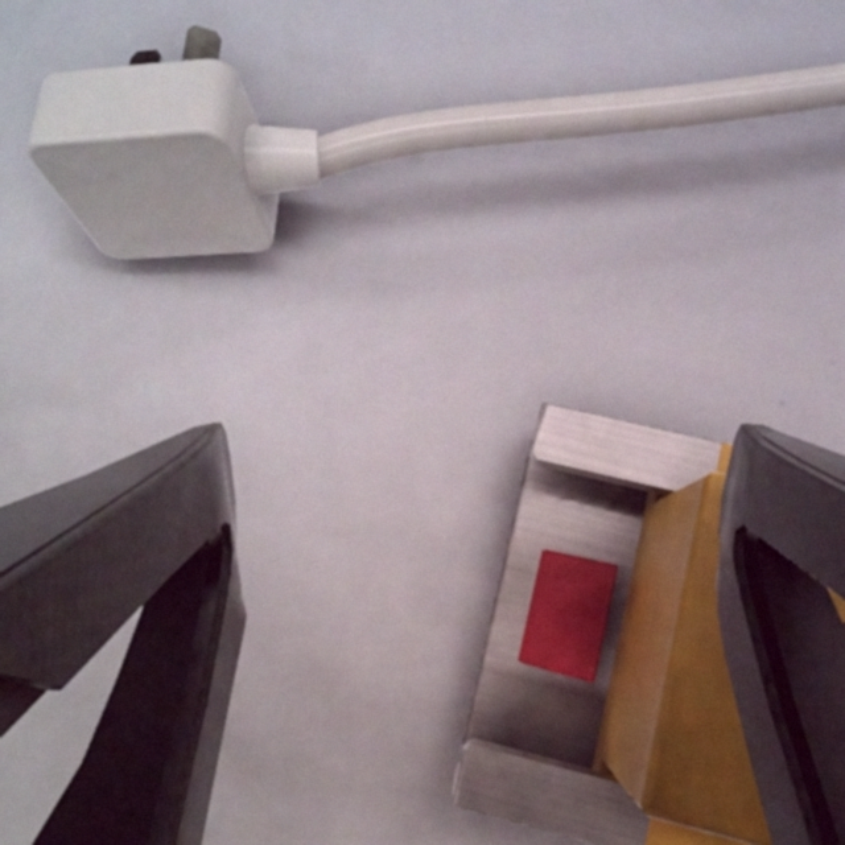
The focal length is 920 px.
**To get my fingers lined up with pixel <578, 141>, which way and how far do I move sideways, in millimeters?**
Right 26 millimeters

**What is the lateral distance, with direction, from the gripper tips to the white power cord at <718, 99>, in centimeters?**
Right 4.6 centimeters

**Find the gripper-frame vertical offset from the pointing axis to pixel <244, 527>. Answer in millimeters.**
Down 49 millimeters

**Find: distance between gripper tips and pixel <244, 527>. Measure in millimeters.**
84 millimeters

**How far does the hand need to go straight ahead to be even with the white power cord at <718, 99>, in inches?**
3.2 inches

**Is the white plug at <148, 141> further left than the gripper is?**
Yes

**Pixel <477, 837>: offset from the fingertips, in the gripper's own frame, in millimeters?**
Right 4 millimeters, down 88 millimeters and forward 16 millimeters

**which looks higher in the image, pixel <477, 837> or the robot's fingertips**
The robot's fingertips

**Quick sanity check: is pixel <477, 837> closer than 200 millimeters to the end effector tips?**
Yes

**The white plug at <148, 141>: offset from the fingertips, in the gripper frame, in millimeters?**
Left 50 millimeters, up 20 millimeters and forward 67 millimeters

